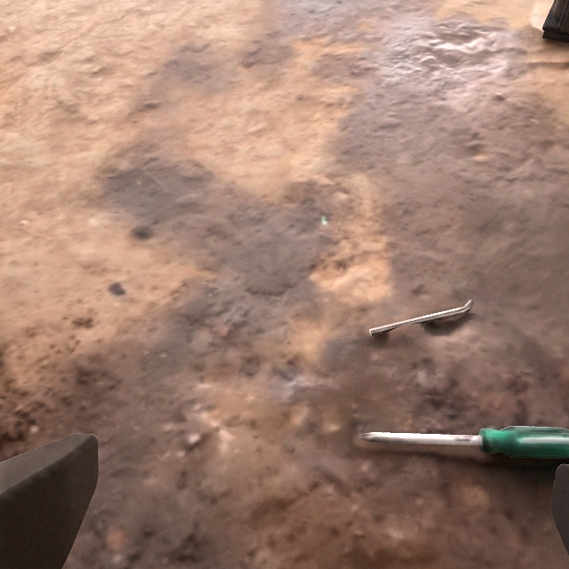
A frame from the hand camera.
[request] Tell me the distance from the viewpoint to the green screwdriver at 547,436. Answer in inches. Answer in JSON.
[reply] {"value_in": 13.7}
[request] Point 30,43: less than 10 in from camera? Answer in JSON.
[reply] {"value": false}
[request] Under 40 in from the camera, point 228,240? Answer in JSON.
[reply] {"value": true}
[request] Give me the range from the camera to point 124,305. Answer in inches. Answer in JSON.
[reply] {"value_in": 17.7}
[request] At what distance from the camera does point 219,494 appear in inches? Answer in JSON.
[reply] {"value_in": 14.0}
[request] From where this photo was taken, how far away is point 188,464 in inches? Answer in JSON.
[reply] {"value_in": 14.5}
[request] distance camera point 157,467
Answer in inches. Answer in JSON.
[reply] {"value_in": 14.6}
